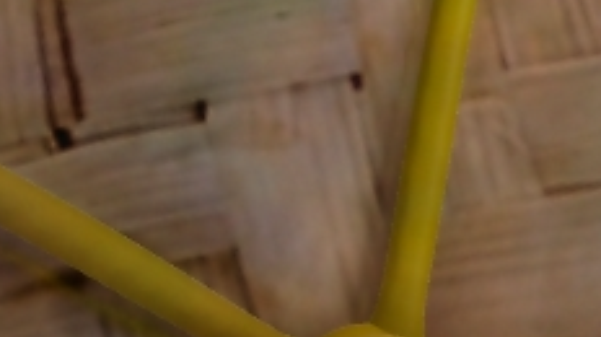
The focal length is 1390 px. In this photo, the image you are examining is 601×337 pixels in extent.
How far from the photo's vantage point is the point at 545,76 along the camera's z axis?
13.3 cm

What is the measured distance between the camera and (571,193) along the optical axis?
13.0 centimetres

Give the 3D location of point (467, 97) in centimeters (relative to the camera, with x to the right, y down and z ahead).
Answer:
(1.6, -0.7, 13.2)

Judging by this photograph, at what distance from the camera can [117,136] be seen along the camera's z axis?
0.131m

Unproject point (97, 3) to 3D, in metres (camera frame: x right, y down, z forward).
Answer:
(-0.020, -0.016, 0.135)

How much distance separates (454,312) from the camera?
0.127 metres

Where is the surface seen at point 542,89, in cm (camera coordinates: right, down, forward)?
(2.3, -0.8, 13.3)

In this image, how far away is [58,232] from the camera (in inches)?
5.01

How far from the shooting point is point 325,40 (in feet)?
0.436

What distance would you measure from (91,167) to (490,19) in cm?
4.1

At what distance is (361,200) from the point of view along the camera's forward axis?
0.423 ft

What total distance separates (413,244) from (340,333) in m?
0.010

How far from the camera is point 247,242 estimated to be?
0.420 ft

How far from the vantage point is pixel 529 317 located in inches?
5.02
